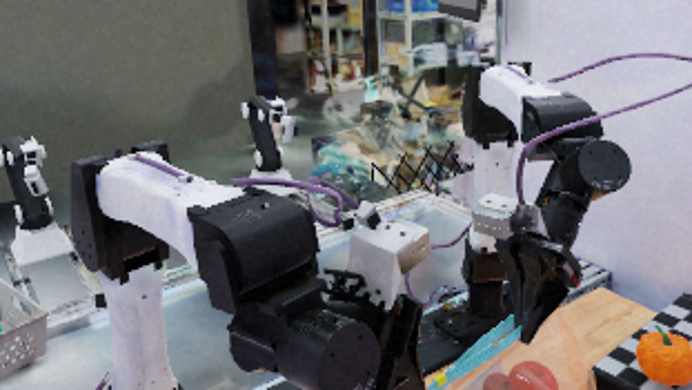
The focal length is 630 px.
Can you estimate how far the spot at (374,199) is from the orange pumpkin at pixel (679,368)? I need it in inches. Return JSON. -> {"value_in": 39.2}
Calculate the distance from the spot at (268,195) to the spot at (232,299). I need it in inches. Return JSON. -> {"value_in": 3.6}
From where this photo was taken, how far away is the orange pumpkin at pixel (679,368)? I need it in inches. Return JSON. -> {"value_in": 35.1}
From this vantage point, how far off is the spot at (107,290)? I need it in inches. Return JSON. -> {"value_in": 27.1}
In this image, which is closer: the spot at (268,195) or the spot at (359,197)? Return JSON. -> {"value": "spot at (268,195)"}
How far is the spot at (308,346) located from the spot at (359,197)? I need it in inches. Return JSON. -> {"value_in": 53.1}
